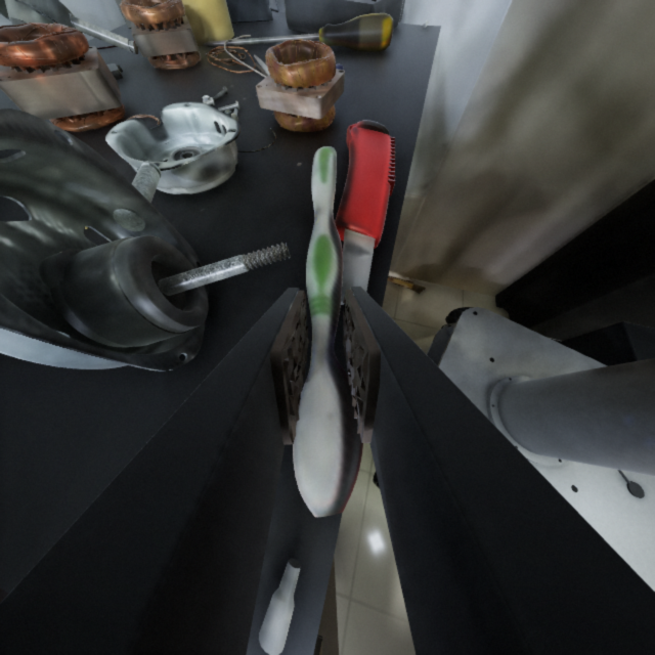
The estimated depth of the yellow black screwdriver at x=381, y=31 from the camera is 28.1 cm.
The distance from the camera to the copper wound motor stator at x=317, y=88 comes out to 18.1 cm.
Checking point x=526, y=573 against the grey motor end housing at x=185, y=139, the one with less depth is point x=526, y=573.
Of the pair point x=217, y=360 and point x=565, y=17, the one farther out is point x=565, y=17.
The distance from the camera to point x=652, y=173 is 47.9 cm.
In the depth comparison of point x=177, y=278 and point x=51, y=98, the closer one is point x=177, y=278.
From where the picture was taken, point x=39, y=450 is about 9.1 cm away.
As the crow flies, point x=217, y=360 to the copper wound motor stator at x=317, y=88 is 25.0 cm.
